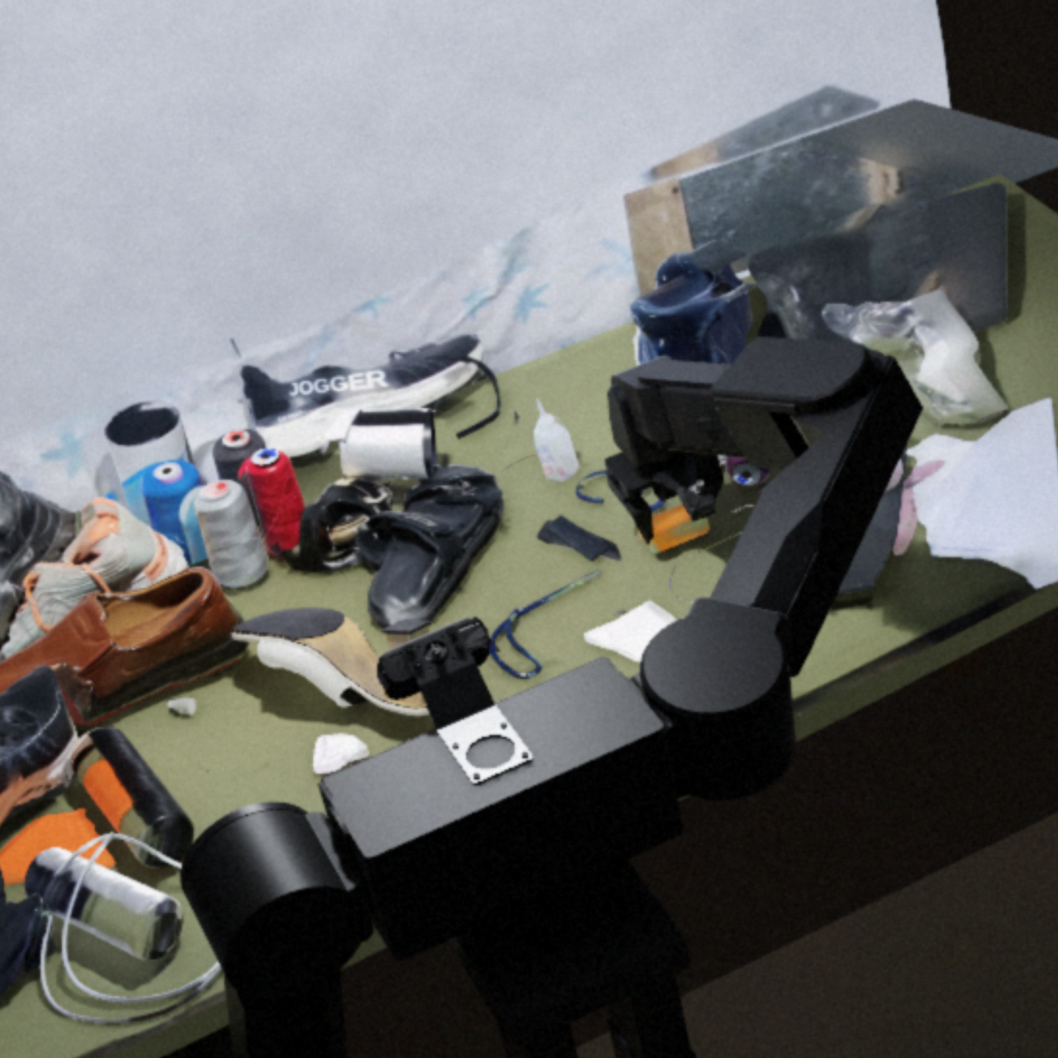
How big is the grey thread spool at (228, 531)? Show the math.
Real size ≈ 11.6 cm
Edge pixels: (212, 483), (247, 584)
Size in the image = √((247 - 212)² + (584 - 483)²) = 107 px
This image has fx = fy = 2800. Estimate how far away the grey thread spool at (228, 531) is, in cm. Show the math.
Depth = focal length · real size / size in the image = 2800 · 11.6 / 107 = 303.6 cm
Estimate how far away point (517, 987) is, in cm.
218.0
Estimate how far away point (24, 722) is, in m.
2.736
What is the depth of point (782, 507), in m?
2.406
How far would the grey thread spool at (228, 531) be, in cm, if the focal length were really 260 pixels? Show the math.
Depth = focal length · real size / size in the image = 260 · 11.6 / 107 = 28.2 cm
